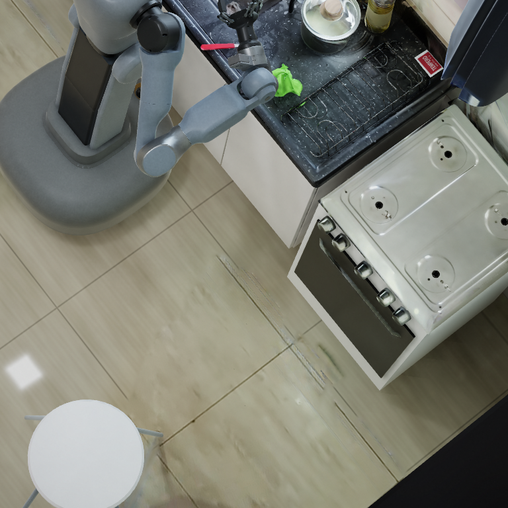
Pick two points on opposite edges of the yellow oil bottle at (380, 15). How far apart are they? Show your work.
True span ≈ 7.4 cm
Edge pixels: (366, 12), (390, 17)
Span in pixels = √((390 - 366)² + (17 - 12)²) = 25 px
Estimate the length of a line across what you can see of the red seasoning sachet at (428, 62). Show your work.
True span ≈ 7.6 cm
Edge pixels: (421, 53), (436, 72)
Span in pixels = √((436 - 421)² + (72 - 53)²) = 24 px
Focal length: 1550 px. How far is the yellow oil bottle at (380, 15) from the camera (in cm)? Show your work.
Distance from the camera = focal length × true span / span in pixels = 1550 × 7.4 / 25 = 458.8 cm
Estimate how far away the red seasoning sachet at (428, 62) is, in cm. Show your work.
Distance from the camera = focal length × true span / span in pixels = 1550 × 7.6 / 24 = 490.8 cm
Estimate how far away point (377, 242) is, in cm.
445.9
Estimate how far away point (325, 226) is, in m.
4.501
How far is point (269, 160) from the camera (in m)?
4.847
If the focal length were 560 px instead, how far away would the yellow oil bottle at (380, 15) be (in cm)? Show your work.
Distance from the camera = focal length × true span / span in pixels = 560 × 7.4 / 25 = 165.8 cm
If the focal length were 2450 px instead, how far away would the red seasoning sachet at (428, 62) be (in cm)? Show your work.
Distance from the camera = focal length × true span / span in pixels = 2450 × 7.6 / 24 = 775.8 cm
